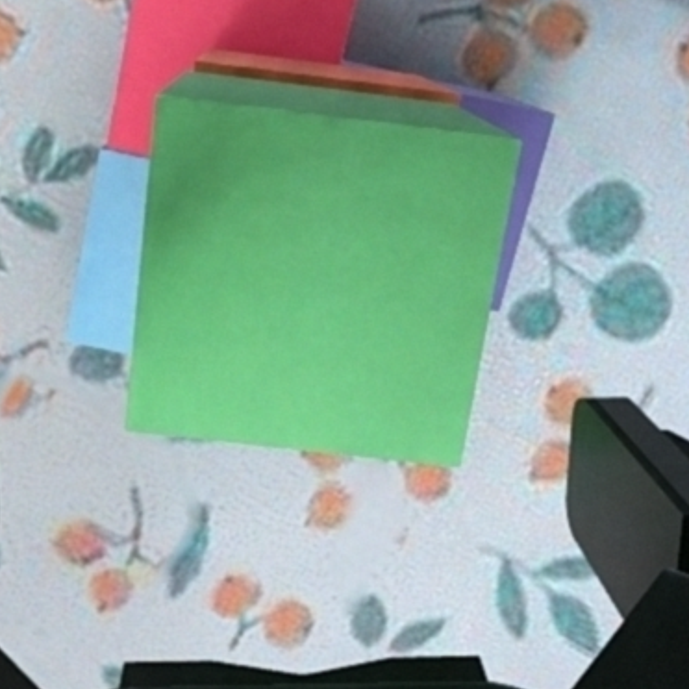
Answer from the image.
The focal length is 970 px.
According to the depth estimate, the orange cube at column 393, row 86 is 0.250 meters from the camera.
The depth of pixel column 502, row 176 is 0.189 meters.
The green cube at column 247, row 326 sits 0.196 meters from the camera.
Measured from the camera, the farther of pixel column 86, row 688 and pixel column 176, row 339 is pixel column 86, row 688.
